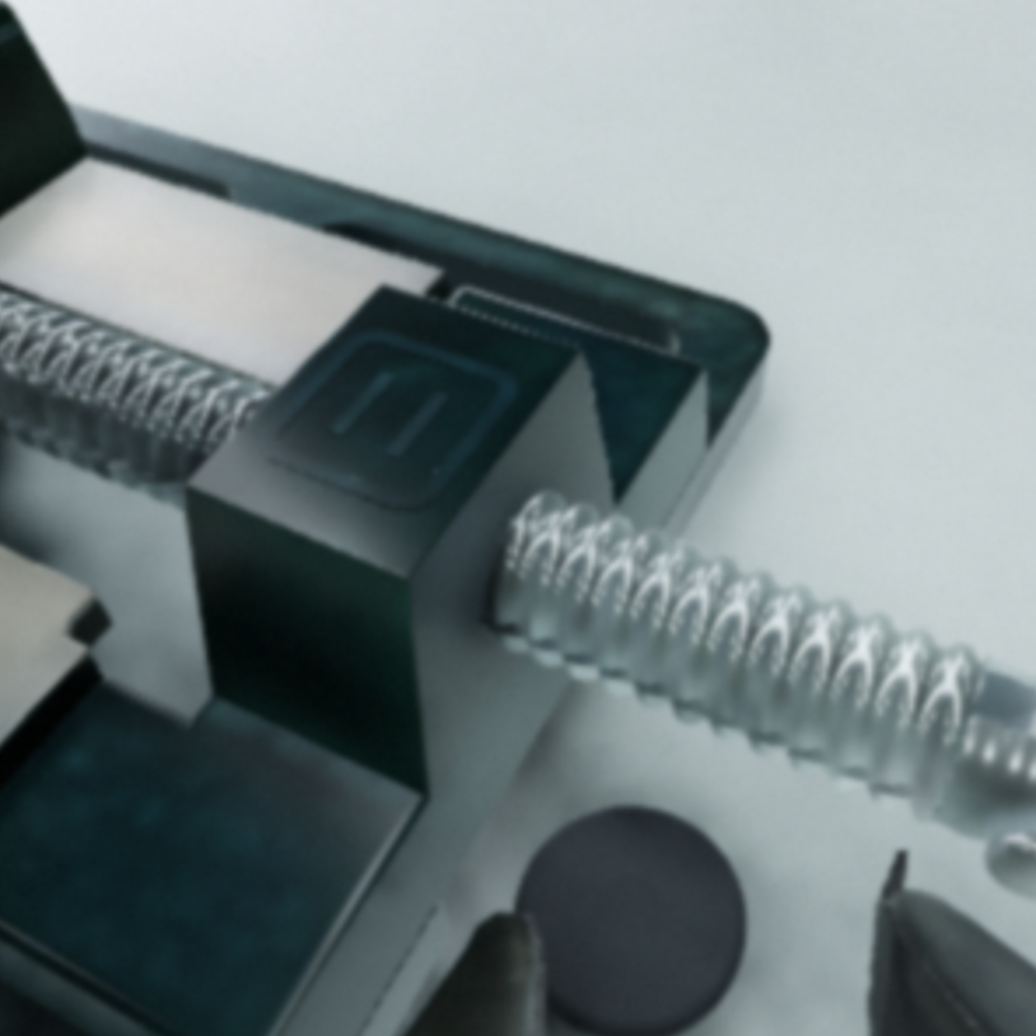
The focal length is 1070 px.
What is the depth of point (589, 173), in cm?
18.0
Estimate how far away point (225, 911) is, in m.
0.079
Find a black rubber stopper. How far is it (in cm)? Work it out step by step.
Location: (666, 922)
Edge pixels: (598, 808), (673, 1035)
Span in the image = √((673 - 598)² + (1035 - 808)²) = 239 px
Real span ≈ 1.9 cm
Distance = focal length · real span / span in the image = 1070 · 1.9 / 239 = 8.5 cm
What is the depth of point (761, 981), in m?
0.098
